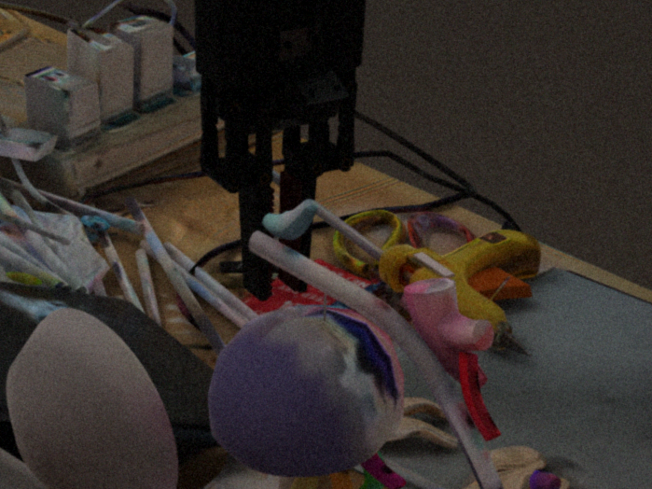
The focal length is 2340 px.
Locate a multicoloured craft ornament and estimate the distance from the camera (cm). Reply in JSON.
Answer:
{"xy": [324, 398], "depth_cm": 91.8}

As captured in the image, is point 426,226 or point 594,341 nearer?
point 594,341

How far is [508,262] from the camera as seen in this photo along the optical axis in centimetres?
150.2

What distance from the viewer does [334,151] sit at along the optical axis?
1363 millimetres

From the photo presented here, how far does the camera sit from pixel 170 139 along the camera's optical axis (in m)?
1.665

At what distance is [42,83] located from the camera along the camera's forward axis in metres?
1.604

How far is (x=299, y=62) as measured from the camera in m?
1.305

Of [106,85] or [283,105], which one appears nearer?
[283,105]

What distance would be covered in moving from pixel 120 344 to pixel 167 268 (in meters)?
0.543

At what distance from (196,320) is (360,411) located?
0.523 meters

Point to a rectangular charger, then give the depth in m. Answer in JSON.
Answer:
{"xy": [50, 88], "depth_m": 1.600}

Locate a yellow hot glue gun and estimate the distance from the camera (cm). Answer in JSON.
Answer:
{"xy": [497, 259], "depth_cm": 149.4}

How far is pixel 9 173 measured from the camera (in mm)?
1635

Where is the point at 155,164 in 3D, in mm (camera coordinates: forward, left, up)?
(1661, 121, 57)

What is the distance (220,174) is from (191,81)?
15.42 inches

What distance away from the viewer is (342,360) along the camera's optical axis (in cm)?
92.6

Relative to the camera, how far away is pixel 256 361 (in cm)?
93.1

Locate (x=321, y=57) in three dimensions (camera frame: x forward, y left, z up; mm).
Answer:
(1308, 3, 104)
